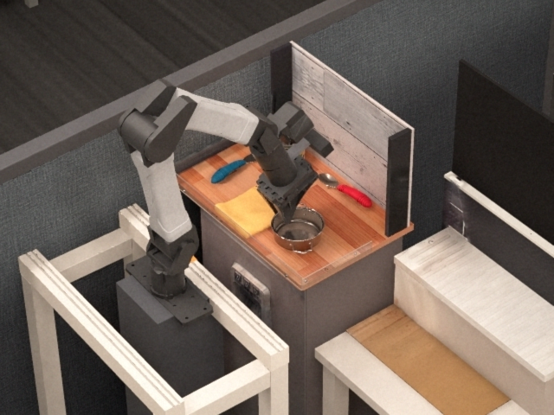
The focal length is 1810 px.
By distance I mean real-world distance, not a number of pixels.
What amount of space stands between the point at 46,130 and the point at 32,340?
4.903ft

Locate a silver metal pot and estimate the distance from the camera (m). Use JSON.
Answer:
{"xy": [298, 235], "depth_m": 3.448}

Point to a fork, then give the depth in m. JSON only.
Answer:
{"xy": [216, 179], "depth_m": 3.567}

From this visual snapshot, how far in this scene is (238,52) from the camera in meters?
3.564

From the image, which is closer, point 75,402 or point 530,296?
point 530,296

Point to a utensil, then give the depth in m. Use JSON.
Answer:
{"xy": [347, 189], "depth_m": 3.525}

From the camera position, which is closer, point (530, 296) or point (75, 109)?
point (530, 296)

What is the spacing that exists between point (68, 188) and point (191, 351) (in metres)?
0.387

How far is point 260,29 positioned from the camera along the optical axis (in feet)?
17.446

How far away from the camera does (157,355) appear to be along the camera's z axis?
333.8 cm

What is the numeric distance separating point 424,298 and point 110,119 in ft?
2.260

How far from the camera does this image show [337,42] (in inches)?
147.09

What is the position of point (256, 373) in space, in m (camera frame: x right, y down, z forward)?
(-0.036, 0.295, 3.231)

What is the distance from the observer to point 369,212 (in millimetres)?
3503

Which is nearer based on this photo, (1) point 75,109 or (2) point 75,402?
(2) point 75,402

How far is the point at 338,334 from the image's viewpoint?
11.553 feet

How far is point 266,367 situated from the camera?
324.3 cm

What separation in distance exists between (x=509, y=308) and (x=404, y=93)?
757mm

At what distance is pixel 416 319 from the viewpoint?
353.0 centimetres

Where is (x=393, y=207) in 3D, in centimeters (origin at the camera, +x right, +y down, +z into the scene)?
(21.8, -0.1, 340.3)
